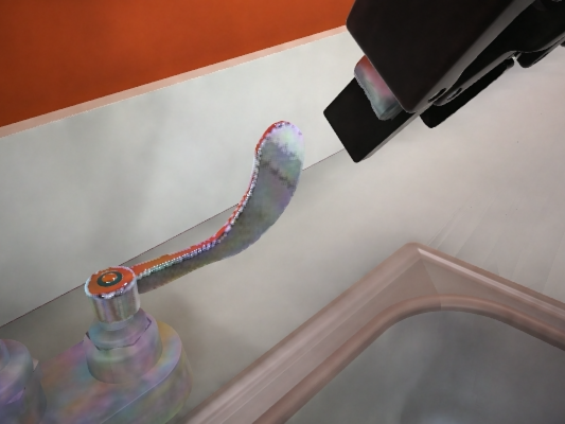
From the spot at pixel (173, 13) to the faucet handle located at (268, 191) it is 0.15 m.
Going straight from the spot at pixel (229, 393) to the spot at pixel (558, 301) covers 0.18 m.
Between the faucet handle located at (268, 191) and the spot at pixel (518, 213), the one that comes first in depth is the faucet handle located at (268, 191).
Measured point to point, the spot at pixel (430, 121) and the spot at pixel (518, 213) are 0.21 m apart.
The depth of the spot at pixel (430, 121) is 0.20 m.
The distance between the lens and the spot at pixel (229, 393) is 0.25 m.
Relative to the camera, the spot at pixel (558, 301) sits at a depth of 0.29 m.
